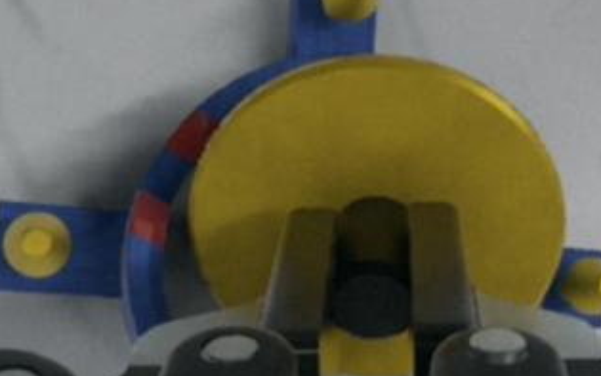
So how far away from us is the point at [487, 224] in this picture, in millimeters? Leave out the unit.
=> 150
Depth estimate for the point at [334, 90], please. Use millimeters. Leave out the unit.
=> 142
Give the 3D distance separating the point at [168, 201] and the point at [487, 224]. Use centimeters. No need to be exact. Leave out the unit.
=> 5
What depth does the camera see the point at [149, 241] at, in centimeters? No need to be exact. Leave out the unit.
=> 16
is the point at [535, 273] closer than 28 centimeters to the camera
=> Yes.
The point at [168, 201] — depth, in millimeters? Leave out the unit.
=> 170
